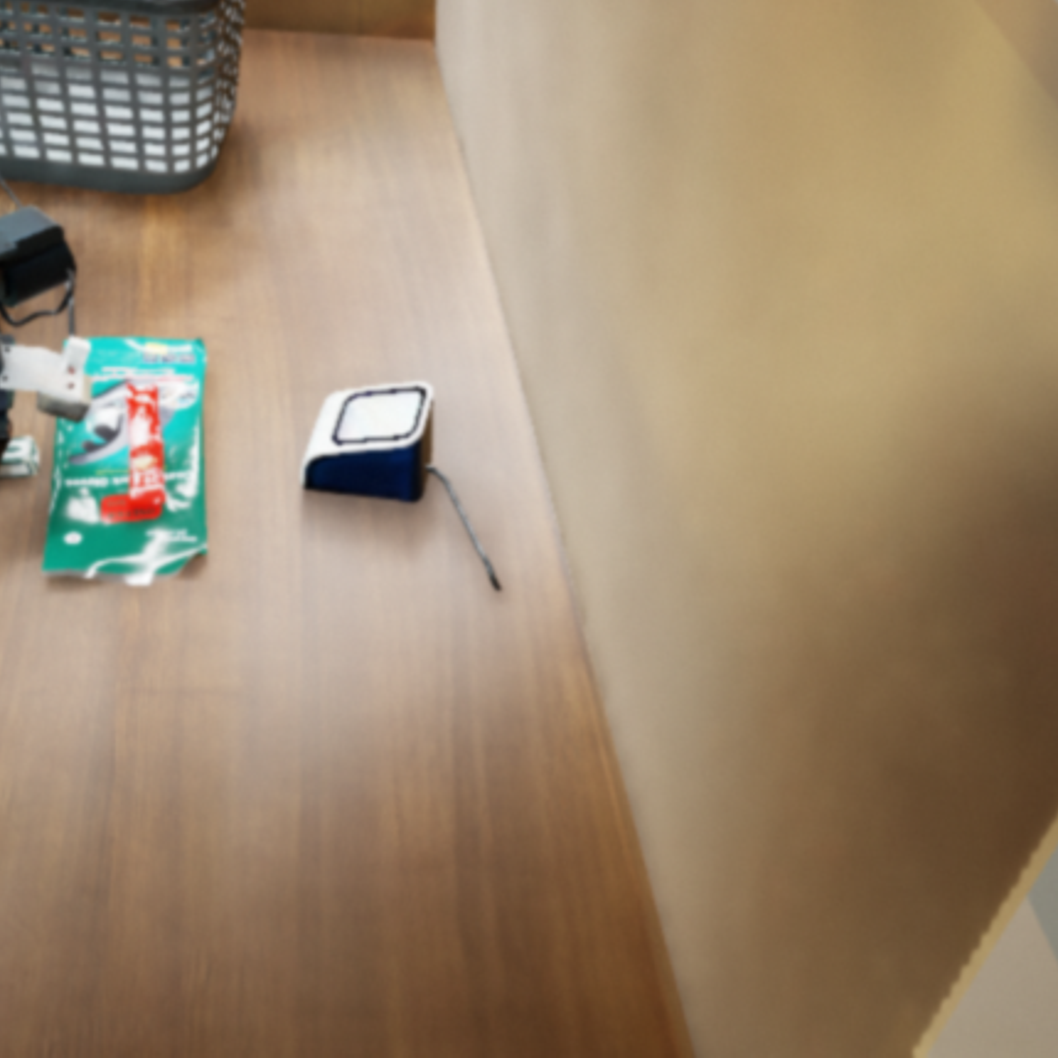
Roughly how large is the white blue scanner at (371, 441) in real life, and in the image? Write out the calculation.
True size ≈ 11.1 cm
Edge pixels: (310, 441), (433, 441)
Size in pixels = 433 - 310 = 123 px
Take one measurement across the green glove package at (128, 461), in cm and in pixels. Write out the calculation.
True size ≈ 13.5 cm
Edge pixels: (54, 461), (203, 461)
Size in pixels = 203 - 54 = 149 px
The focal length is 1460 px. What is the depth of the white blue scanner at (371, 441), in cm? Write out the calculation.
Distance from the camera = focal length · true size / size in pixels = 1460 · 11.1 / 123 = 131.8 cm
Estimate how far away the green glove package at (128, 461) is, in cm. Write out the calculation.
Distance from the camera = focal length · true size / size in pixels = 1460 · 13.5 / 149 = 132.3 cm
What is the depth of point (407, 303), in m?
1.572
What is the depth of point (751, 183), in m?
0.812
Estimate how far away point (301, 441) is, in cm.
140.2
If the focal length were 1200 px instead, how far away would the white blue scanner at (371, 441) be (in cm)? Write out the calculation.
Distance from the camera = focal length · true size / size in pixels = 1200 · 11.1 / 123 = 108.3 cm
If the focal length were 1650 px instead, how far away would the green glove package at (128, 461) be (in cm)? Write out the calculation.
Distance from the camera = focal length · true size / size in pixels = 1650 · 13.5 / 149 = 149.5 cm
